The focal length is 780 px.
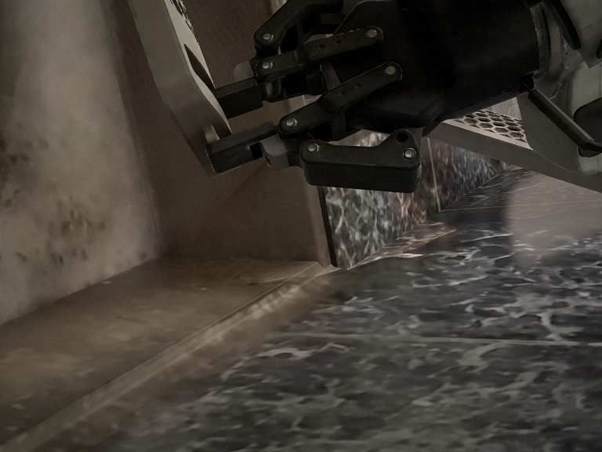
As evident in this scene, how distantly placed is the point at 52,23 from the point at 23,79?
57mm

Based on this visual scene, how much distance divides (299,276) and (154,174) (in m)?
0.168

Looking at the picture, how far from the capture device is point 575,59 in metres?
0.391

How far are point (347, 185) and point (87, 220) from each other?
31.0 centimetres

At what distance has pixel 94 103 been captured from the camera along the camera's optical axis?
2.140 feet

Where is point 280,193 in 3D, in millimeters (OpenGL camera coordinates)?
(-17, 26, -634)

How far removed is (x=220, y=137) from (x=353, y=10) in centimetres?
10.0

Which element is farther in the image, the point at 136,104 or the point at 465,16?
the point at 136,104

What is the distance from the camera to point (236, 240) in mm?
664

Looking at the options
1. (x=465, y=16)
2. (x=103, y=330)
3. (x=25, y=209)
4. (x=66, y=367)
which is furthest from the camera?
(x=25, y=209)

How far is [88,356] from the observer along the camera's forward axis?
1.610 feet

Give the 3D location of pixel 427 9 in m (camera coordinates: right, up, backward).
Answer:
(0.063, 0.108, -0.389)

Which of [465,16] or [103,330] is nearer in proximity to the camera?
[465,16]

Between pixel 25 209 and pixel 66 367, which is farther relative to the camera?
pixel 25 209

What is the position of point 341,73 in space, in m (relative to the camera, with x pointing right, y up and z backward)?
(0.021, 0.079, -0.407)

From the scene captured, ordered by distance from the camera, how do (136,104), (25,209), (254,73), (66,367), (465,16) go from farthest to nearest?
(136,104), (25,209), (66,367), (254,73), (465,16)

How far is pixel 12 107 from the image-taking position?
0.587 m

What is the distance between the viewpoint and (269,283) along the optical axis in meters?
0.593

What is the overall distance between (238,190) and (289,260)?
72 mm

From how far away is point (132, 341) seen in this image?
19.98 inches

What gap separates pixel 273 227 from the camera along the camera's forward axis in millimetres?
645

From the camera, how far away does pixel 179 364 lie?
48.7 cm

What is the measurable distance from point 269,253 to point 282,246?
0.050ft
